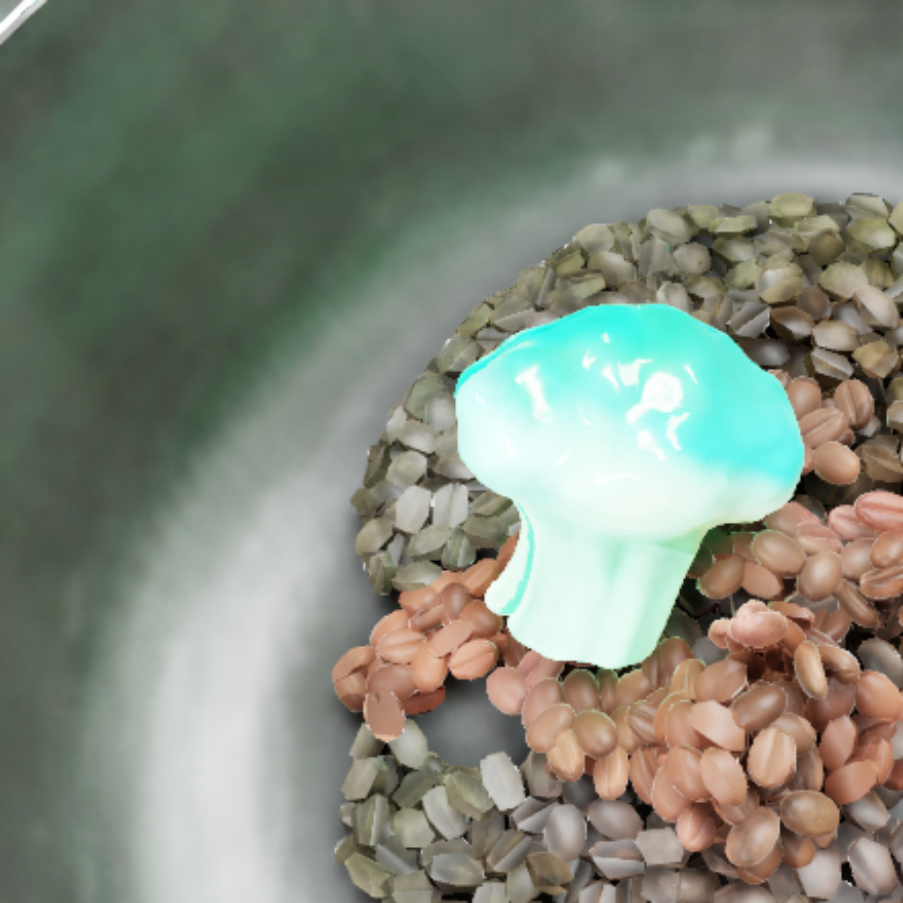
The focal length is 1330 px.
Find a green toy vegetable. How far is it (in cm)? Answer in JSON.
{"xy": [661, 419], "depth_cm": 20.2}
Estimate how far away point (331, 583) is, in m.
0.266
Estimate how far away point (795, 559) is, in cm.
23.0
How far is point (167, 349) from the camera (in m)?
0.248
